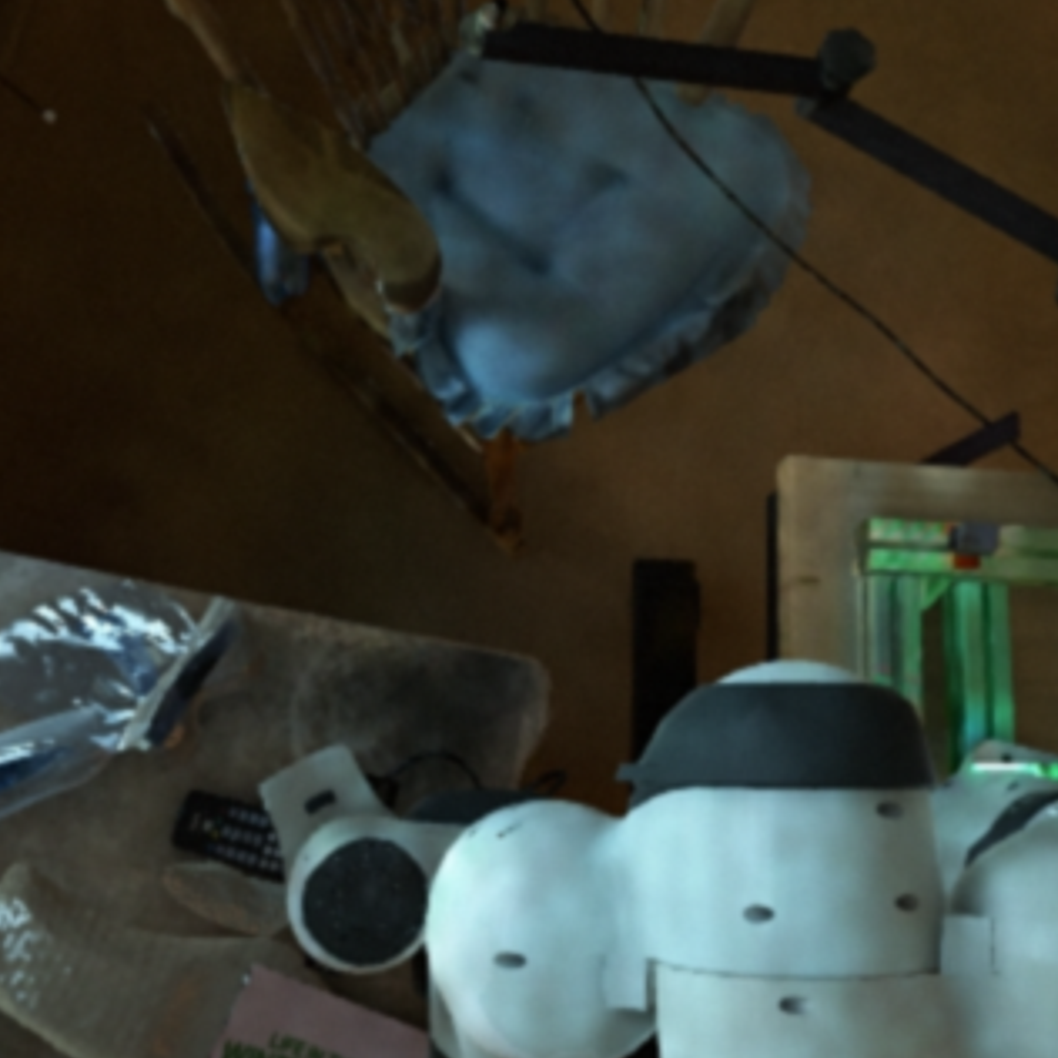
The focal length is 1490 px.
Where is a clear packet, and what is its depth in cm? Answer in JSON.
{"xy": [169, 741], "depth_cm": 112.4}
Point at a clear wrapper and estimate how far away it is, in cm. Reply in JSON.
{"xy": [132, 647], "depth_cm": 116.9}
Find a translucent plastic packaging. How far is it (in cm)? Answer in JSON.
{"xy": [165, 1029], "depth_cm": 108.6}
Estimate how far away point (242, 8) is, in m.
1.927
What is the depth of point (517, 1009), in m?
0.566
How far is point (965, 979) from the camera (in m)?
0.531
